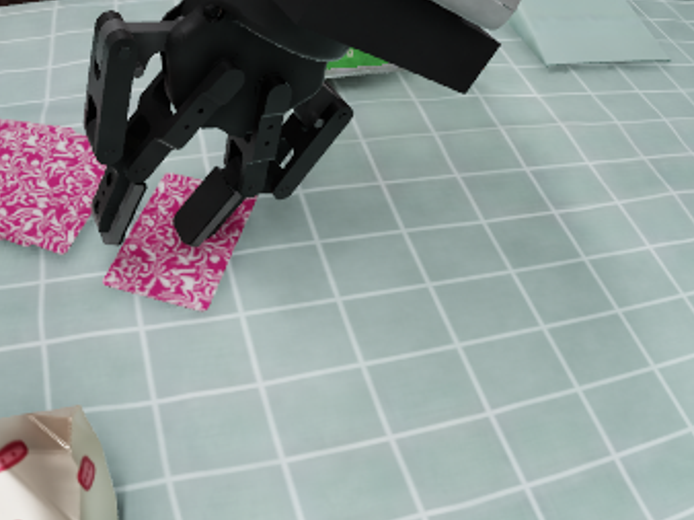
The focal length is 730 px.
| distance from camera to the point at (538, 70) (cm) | 53.0 |
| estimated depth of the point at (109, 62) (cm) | 26.4 |
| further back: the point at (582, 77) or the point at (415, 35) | point at (582, 77) |
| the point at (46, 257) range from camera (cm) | 35.6 |
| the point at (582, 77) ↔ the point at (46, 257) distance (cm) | 40.4 |
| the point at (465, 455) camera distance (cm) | 30.7 |
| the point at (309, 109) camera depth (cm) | 34.7 |
